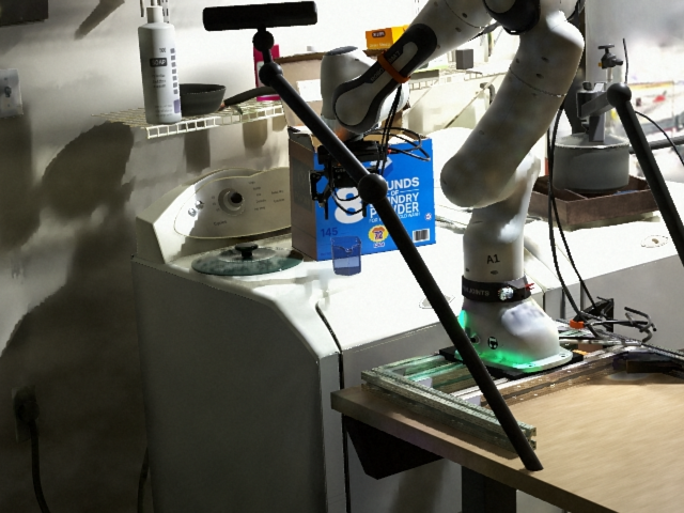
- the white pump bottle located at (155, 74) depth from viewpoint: 283 centimeters
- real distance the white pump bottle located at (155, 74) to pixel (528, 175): 91 centimeters
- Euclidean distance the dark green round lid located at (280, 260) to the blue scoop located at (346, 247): 15 centimeters
